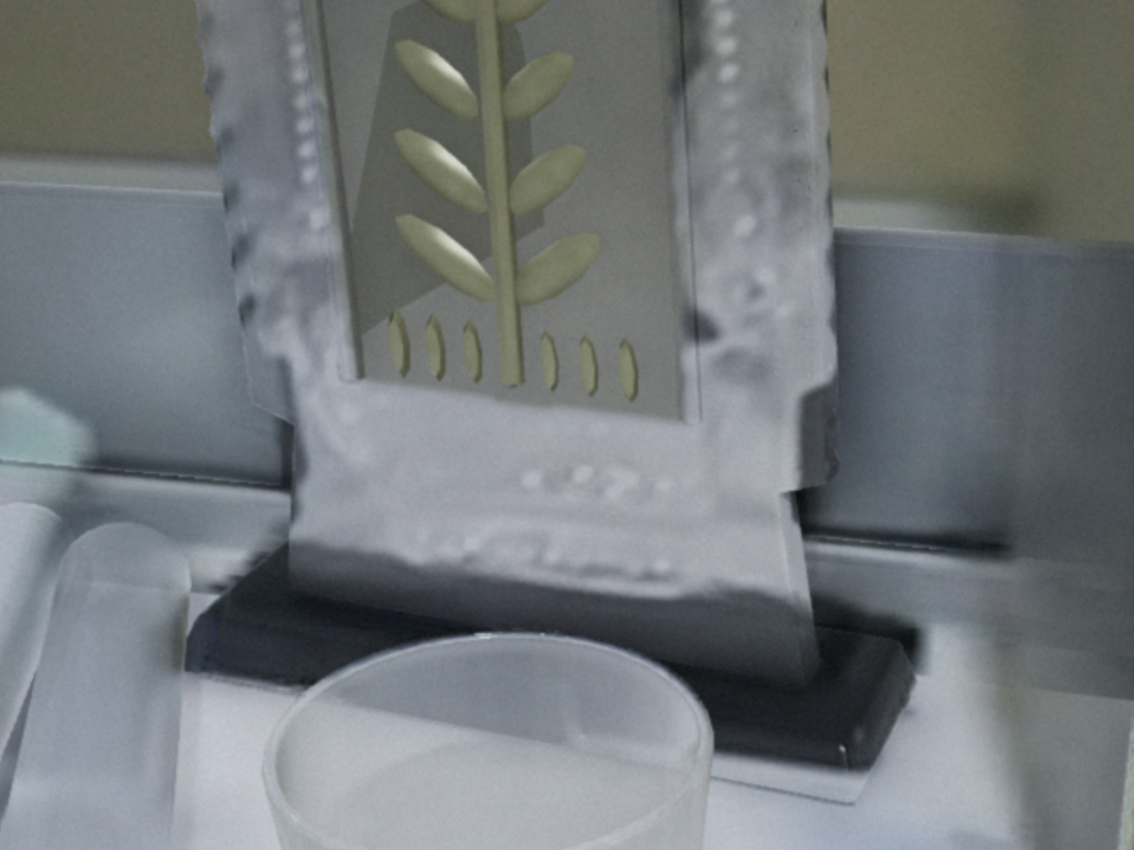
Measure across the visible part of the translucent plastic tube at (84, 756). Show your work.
Real size ≈ 1.7 cm
Opposite edges: (21, 743), (176, 776)
Size in the image = √((176 - 21)² + (776 - 743)²) = 158 px
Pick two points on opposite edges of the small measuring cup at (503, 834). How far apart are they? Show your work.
Real size ≈ 3.7 cm
Opposite edges: (277, 834), (703, 834)
Size in the image = 703 - 277 = 426 px
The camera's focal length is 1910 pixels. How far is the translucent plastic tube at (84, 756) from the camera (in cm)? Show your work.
Distance = focal length · real size / size in the image = 1910 · 1.7 / 158 = 20.6 cm
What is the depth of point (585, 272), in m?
0.216
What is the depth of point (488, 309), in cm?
22.2
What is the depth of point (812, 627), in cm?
22.7
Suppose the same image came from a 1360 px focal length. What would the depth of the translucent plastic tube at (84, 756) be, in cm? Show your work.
Distance = focal length · real size / size in the image = 1360 · 1.7 / 158 = 14.6 cm
